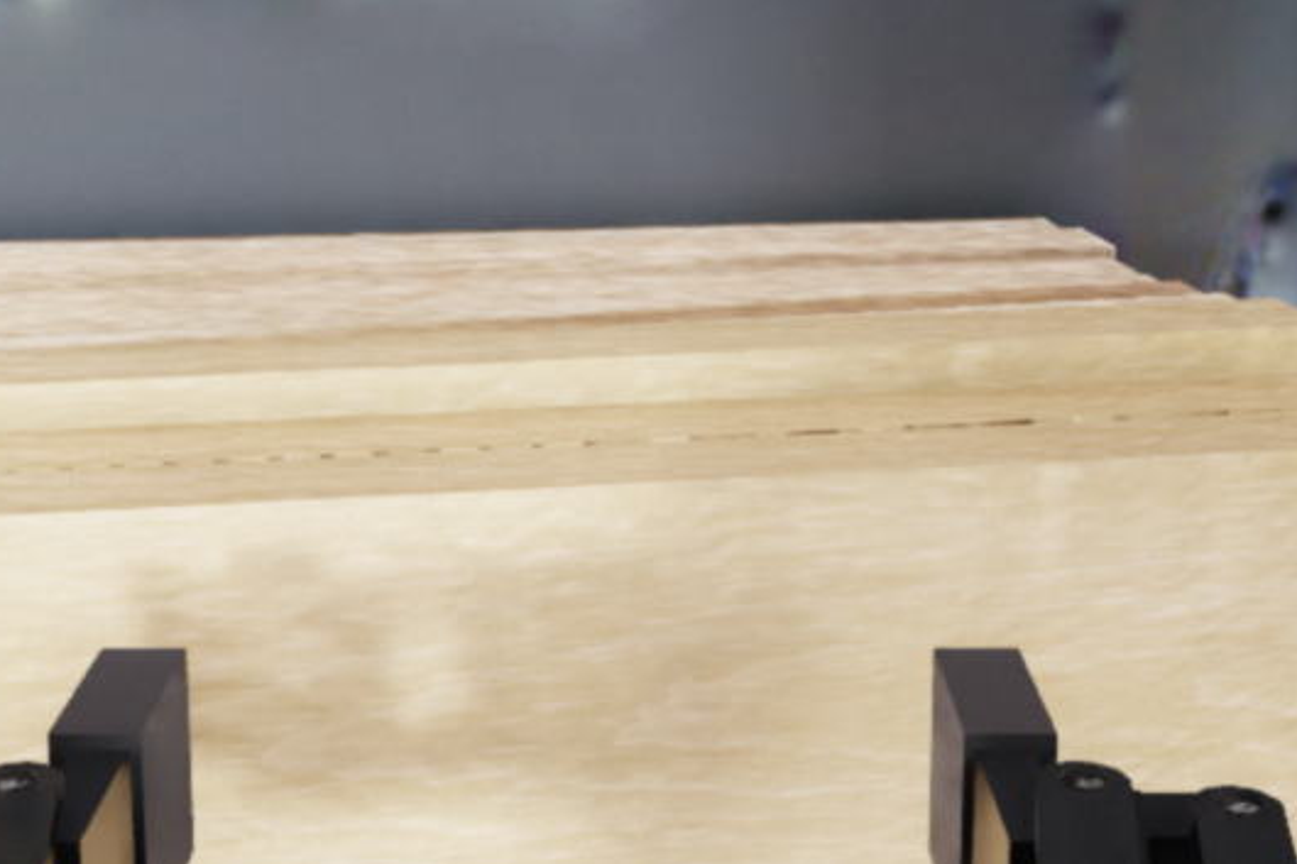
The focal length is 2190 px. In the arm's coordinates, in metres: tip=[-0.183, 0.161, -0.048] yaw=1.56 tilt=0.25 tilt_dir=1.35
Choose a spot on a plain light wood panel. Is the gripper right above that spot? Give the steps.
Plain light wood panel: pixel (852, 417)
Going straight down, the gripper lands at: (474, 562)
Gap right in the picture ~ 0.046 m
Gap up in the picture ~ 0.006 m
Picture right, in the arm's axes = (cos(yaw), sin(yaw)) = (cos(1.56), sin(1.56)) = (0.011, 1.000)
Picture up, in the arm's axes = (-sin(yaw), cos(yaw)) = (-1.000, 0.011)
Move = gap right * picture right + gap up * picture up = 0.046 * (0.011, 1.000) + 0.006 * (-1.000, 0.011) = (-0.005, 0.046) m
New position = tip + move = (-0.183, 0.161) + (-0.005, 0.046) = (-0.188, 0.207) m
Length of the move = sqrt((-0.005)**2 + 0.046**2) = 0.046 m
Lined up (within 0.02 m)? 0.046 >= 0.02, so no
